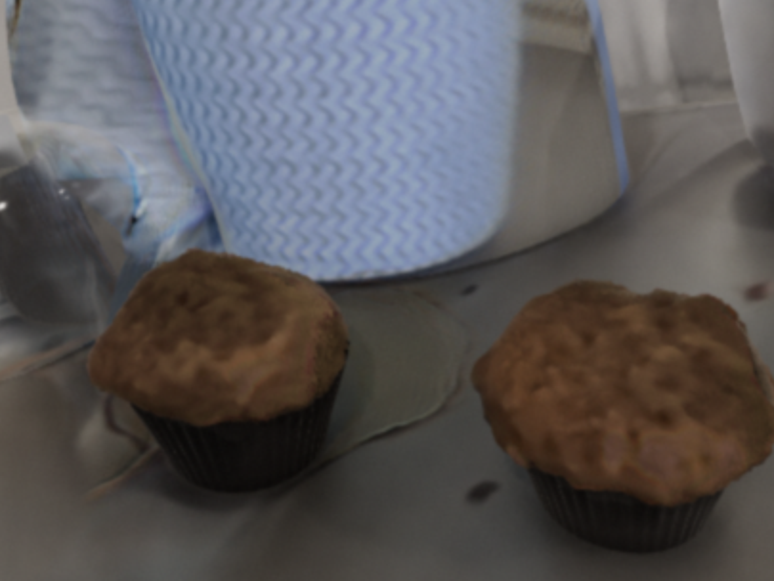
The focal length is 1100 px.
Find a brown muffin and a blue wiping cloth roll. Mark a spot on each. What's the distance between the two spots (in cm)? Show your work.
Brown muffin: pixel (228, 392), depth ≈ 29.9 cm
Blue wiping cloth roll: pixel (335, 106), depth ≈ 40.4 cm
Offset in the image plane ≈ 9.1 cm
Depth offset = 40.4 − 29.9 = 10.5 cm
Distance = √(offset in the image plane² + depth offset²) = √(9.1² + 10.5²) = 13.9 cm
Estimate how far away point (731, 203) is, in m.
0.468
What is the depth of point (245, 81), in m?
0.405
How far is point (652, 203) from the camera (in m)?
0.475
